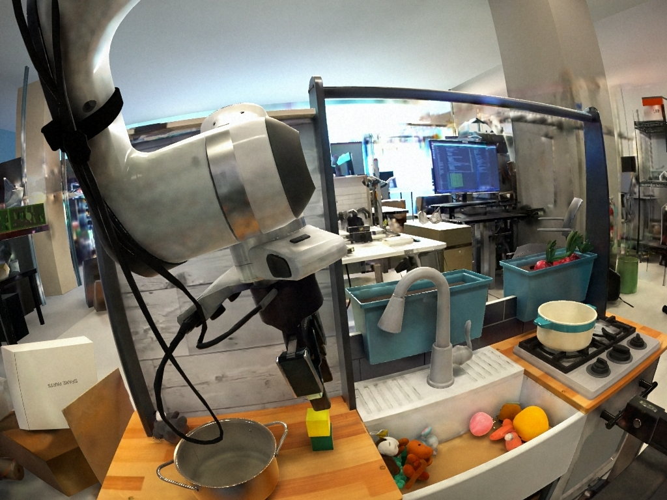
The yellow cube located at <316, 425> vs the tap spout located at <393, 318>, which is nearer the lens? The yellow cube, by the look of it.
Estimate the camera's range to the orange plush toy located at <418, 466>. Roughly 428 millimetres from the viewpoint.
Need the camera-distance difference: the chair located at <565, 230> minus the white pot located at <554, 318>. Just about 940 millimetres.
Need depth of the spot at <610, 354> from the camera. About 465 millimetres.
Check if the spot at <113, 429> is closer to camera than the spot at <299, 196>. no
